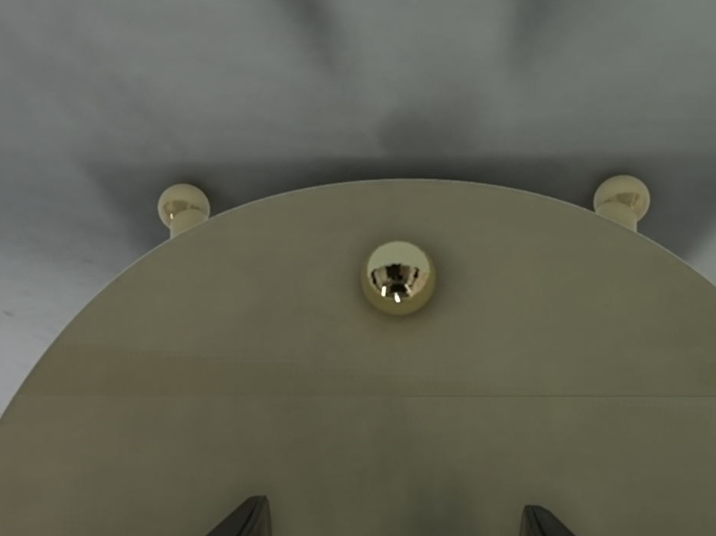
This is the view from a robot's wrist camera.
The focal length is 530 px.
To grasp pixel (669, 429), the jaws have to slide right.
The sideways correction needed to align the end effector with pixel (146, 108) is 7.5 cm to the left.
To point right at pixel (146, 108), the image-frame shift for the gripper is up.
